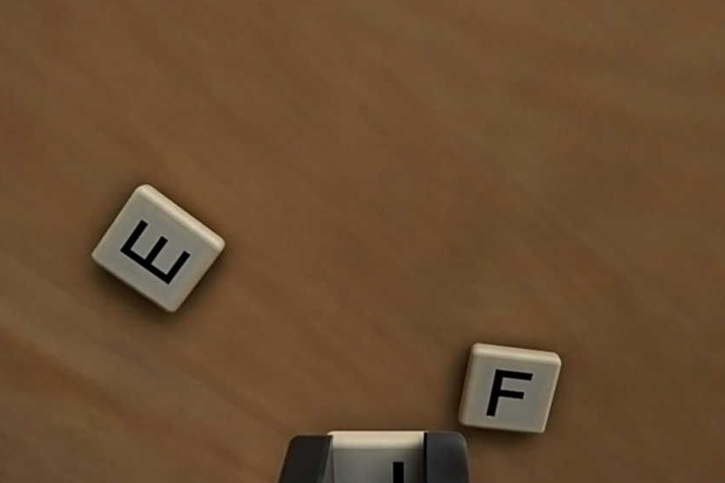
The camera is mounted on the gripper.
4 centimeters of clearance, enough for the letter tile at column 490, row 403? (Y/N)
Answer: Y.
